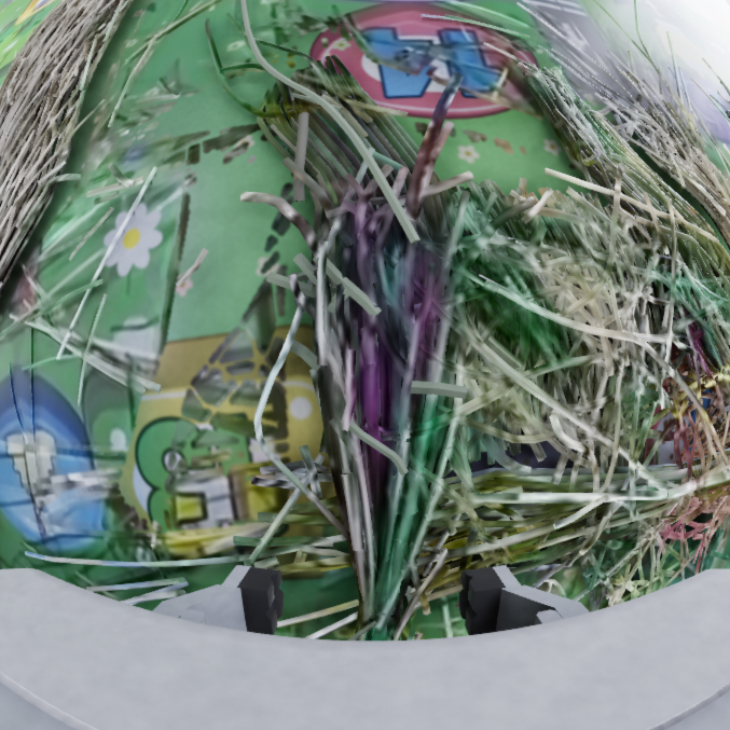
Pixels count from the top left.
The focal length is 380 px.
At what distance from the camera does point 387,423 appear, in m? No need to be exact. 0.14
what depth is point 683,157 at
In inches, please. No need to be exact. 6
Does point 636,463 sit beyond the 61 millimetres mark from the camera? yes
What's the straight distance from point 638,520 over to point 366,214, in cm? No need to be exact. 18
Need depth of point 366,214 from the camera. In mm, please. 142
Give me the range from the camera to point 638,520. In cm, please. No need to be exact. 13
